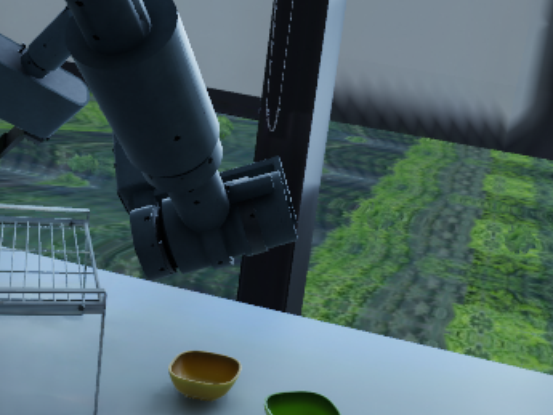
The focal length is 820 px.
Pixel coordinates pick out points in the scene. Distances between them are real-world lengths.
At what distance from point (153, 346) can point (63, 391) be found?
18.6 cm

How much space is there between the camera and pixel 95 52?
0.516 m

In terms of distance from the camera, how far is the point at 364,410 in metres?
1.129

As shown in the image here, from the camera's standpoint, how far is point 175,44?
52.0cm

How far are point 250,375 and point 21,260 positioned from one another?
1.845ft

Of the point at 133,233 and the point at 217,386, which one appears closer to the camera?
the point at 133,233

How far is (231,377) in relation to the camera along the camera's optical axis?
114.4 cm

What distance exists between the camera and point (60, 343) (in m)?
1.219

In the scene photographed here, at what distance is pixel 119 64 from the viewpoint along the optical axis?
19.96 inches

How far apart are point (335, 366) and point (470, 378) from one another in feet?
0.702

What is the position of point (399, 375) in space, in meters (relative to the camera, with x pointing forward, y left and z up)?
(1.248, -0.190, -0.258)

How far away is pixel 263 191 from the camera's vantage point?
0.704 m

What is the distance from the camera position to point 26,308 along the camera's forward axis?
96.2 centimetres

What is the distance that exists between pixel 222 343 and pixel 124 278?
30.2cm

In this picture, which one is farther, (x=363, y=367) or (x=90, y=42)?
(x=363, y=367)

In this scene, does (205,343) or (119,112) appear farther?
(205,343)

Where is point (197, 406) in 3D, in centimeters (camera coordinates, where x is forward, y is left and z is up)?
(109.0, 10.3, -26.3)
